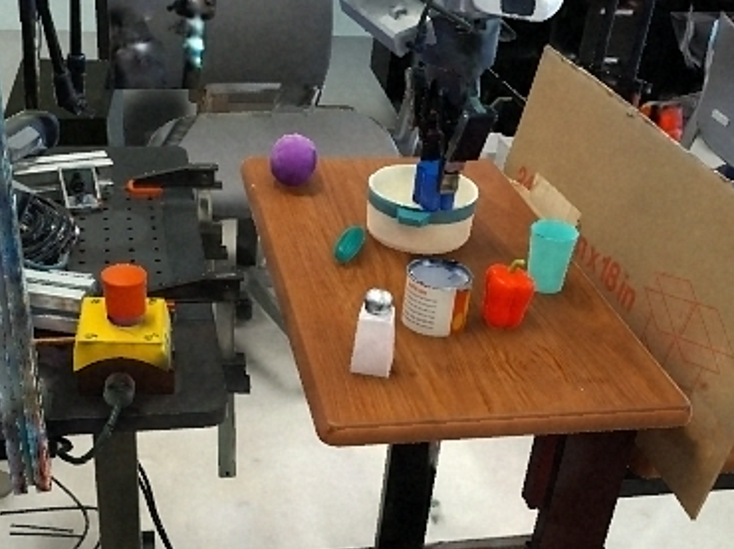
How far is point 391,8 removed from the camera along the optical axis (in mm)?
901

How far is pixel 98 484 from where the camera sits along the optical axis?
1.188m

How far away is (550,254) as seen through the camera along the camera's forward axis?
3.518 ft

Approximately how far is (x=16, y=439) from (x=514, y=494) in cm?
133.6

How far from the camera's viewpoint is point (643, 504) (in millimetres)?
1977

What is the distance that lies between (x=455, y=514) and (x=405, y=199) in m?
0.861

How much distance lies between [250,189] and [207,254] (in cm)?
9.9

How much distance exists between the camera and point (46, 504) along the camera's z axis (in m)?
1.824

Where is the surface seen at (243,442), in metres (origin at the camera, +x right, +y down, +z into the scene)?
(-0.249, 0.340, 2.041)

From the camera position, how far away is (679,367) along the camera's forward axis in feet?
3.327

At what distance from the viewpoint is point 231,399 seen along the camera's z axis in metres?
1.054

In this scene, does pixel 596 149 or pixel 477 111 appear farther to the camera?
pixel 596 149

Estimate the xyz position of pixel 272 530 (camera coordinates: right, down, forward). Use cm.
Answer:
(-17.0, 46.2, 181.6)

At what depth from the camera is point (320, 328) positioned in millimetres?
992

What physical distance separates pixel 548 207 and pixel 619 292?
8.02 inches

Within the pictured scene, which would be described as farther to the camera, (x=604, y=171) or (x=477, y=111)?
(x=604, y=171)
